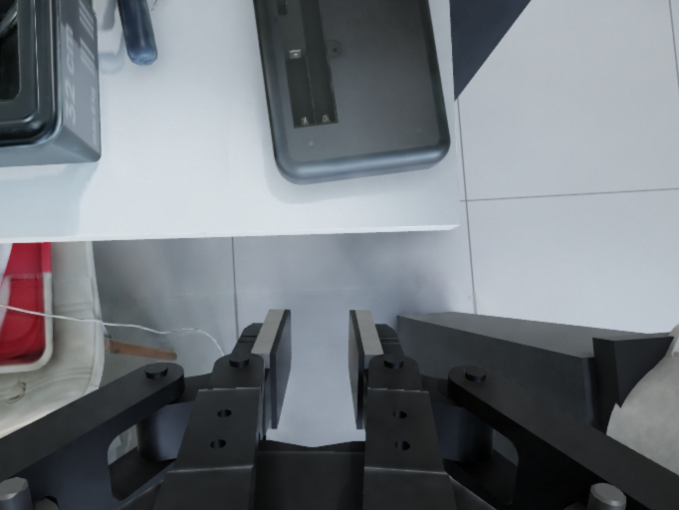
<question>Checking: how far is the black keyboard seen at <368, 39> from my camera right now? Report lengths in millimeters.</question>
<answer>About 352 mm</answer>
<question>Give me the depth of the black toolbox seen at <76, 104>. Report lengths in millimeters.</question>
<answer>About 319 mm</answer>
<question>What's farther from the viewpoint: the spot at <496, 55> or the large dark blue screwdriver seen at <134, 6>?</question>
<answer>The spot at <496, 55></answer>
<question>Compute the depth of the spot at <498, 350> in camera coordinates. Report lengths in millimeters.</question>
<answer>About 545 mm</answer>
<question>What distance is there between the black toolbox seen at <76, 104> and the spot at <496, 55>? Report lengths in millimeters.</question>
<answer>About 1160 mm</answer>
<question>Need the closer of the spot at <660, 444> and the spot at <507, 505> to the camera.</question>
<answer>The spot at <507, 505></answer>
<question>Which of the spot at <390, 90> or the spot at <6, 17> is the shorter distance from the camera?</question>
<answer>The spot at <6, 17></answer>
